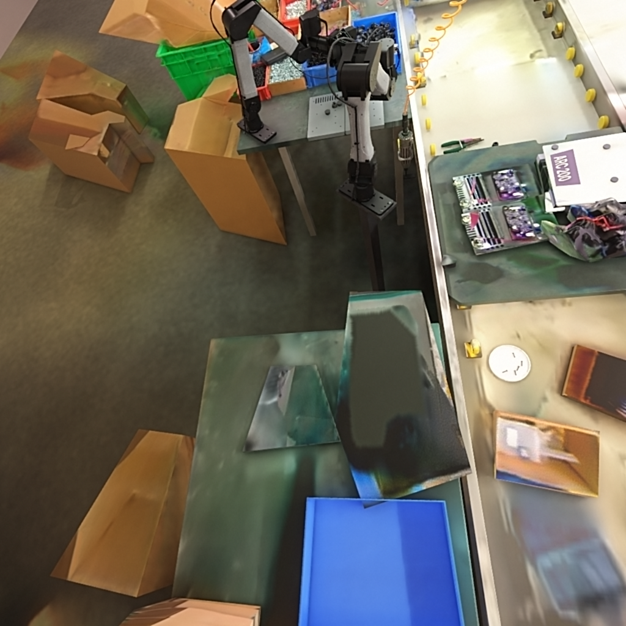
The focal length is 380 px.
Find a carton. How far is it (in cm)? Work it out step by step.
Pixel: (106, 150)
Opposite edges: (31, 126), (153, 161)
Span in pixels = √((153 − 31)² + (161 − 126)²) = 127 px
Actual span ≈ 90.6 cm
Depth = focal length × actual span ÷ span in pixels = 380 × 90.6 ÷ 127 = 271.1 cm
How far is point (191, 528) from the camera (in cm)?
96.3
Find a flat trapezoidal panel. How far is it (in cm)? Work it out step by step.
Pixel: (299, 406)
Opposite edges: (282, 366), (291, 446)
Span in pixels = √((291 − 282)² + (446 − 366)²) = 81 px
Actual span ≈ 21.9 cm
Depth = focal length × actual span ÷ span in pixels = 380 × 21.9 ÷ 81 = 102.7 cm
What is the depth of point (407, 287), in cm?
196.0
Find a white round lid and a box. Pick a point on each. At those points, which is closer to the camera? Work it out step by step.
White round lid: at (502, 359), depth ≈ 103.3 cm
Box: at (541, 465), depth ≈ 87.5 cm
Compare the depths: 87.5 < 103.3
Closer to the camera: box
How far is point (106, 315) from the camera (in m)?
2.331
